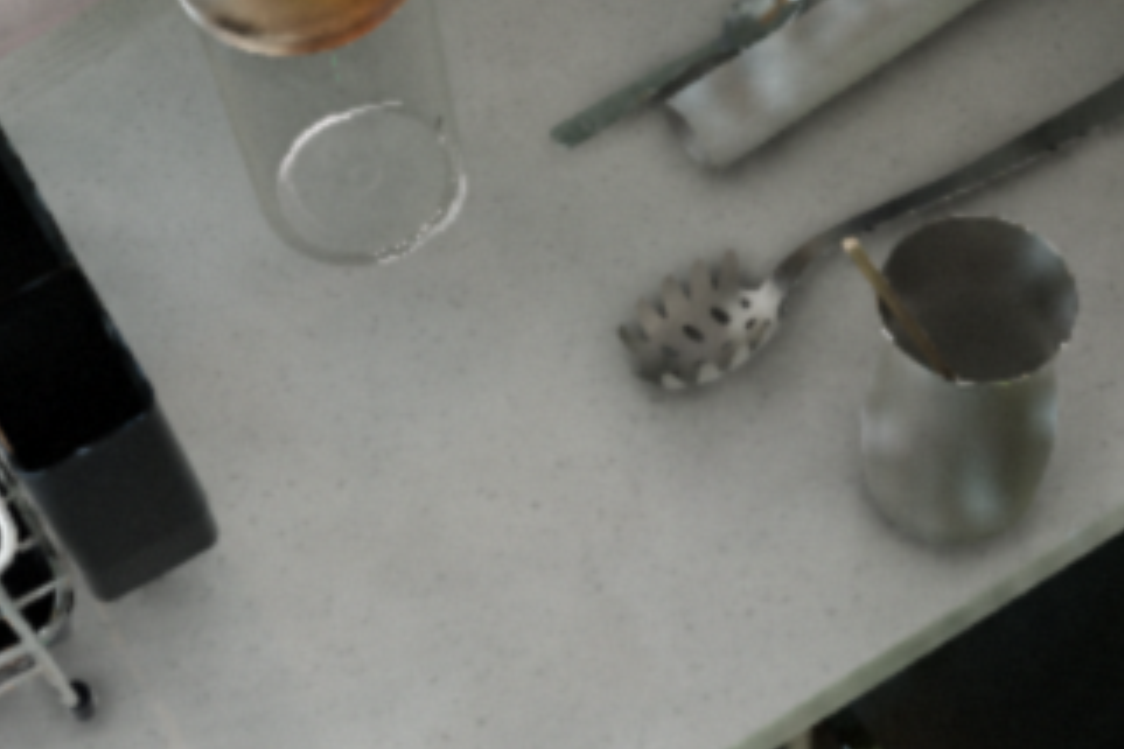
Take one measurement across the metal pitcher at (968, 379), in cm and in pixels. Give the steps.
Actual size ≈ 7.8 cm
Opposite edges: (872, 366), (1056, 392)
Size in pixels = √((1056 − 872)² + (392 − 366)²) = 186 px
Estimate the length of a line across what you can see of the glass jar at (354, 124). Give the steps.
Actual size ≈ 10.6 cm
Opposite edges: (241, 154), (451, 100)
Size in pixels = √((451 − 241)² + (154 − 100)²) = 217 px
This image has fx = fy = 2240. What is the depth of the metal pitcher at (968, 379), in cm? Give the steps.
Distance from the camera = focal length × actual size ÷ size in pixels = 2240 × 7.8 ÷ 186 = 93.9 cm
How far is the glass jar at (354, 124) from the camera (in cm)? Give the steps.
Distance from the camera = focal length × actual size ÷ size in pixels = 2240 × 10.6 ÷ 217 = 109.4 cm
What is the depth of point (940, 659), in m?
1.12
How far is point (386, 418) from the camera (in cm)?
110.0
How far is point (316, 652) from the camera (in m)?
1.04
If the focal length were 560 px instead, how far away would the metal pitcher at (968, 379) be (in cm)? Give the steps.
Distance from the camera = focal length × actual size ÷ size in pixels = 560 × 7.8 ÷ 186 = 23.5 cm
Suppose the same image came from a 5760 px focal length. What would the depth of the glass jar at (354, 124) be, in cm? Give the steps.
Distance from the camera = focal length × actual size ÷ size in pixels = 5760 × 10.6 ÷ 217 = 281.4 cm
